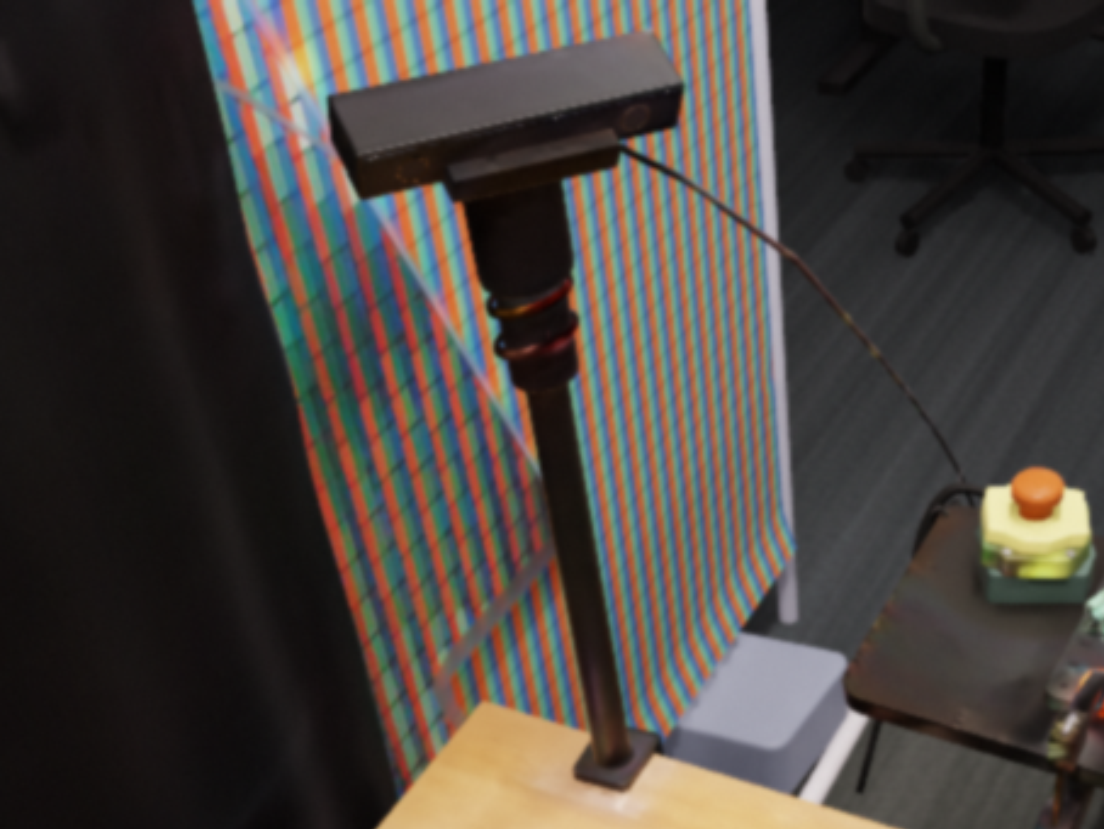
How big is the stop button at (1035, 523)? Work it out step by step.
Physical span ≈ 10.3 cm
Edge pixels: (1035, 469), (1035, 602)
Apparent span = 602 - 469 = 133 px
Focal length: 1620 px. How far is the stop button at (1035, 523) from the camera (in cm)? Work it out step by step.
Depth = focal length × physical span / apparent span = 1620 × 10.3 / 133 = 125.5 cm
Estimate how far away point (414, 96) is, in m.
0.794
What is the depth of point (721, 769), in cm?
221.0
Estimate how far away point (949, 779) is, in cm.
226.4
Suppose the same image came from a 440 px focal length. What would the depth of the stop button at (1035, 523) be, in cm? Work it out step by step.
Depth = focal length × physical span / apparent span = 440 × 10.3 / 133 = 34.1 cm
